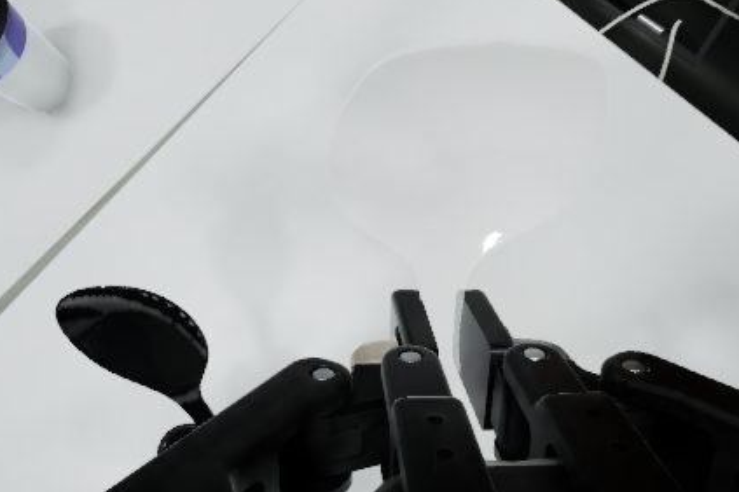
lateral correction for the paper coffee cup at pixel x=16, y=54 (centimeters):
left 24.9
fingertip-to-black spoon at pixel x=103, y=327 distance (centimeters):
16.7
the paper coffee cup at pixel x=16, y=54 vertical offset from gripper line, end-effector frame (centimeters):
up 6.0
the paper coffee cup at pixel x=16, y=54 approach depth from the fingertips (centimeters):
33.0
